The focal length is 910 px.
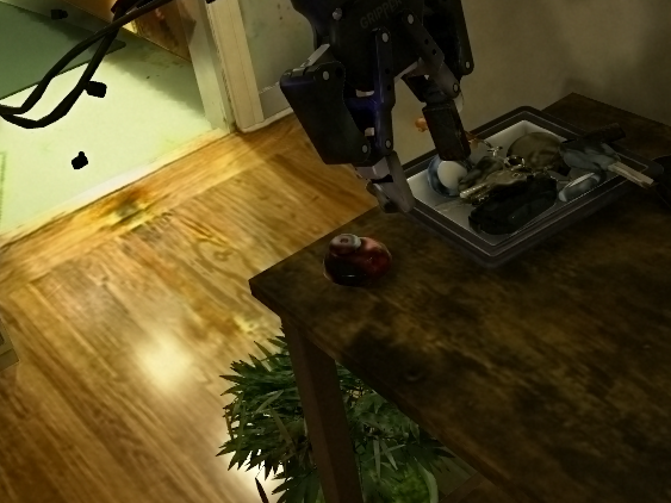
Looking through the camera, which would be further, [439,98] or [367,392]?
[367,392]

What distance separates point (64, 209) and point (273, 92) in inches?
24.90

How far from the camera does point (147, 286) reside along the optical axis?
1944 millimetres

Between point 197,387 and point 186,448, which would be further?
point 197,387

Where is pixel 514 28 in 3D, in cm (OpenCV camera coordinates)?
(16.1, -20.2, 82.4)

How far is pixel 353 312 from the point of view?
60.3cm

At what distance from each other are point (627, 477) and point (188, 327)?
1.419 meters

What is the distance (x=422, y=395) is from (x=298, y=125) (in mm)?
1943

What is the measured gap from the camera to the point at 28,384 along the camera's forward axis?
174.6 centimetres

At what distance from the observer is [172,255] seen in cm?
202.4

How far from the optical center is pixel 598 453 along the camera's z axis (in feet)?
1.579

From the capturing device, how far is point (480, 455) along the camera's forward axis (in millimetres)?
491

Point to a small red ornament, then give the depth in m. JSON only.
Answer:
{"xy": [346, 249], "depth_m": 0.612}

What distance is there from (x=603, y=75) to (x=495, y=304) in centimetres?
28.2

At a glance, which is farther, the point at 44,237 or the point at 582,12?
the point at 44,237

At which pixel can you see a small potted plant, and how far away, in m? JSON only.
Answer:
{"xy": [281, 397], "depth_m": 1.008}

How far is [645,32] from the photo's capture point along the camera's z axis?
712 mm

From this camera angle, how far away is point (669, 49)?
701mm

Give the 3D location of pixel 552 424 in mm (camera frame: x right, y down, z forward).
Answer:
(119, 96, 502)
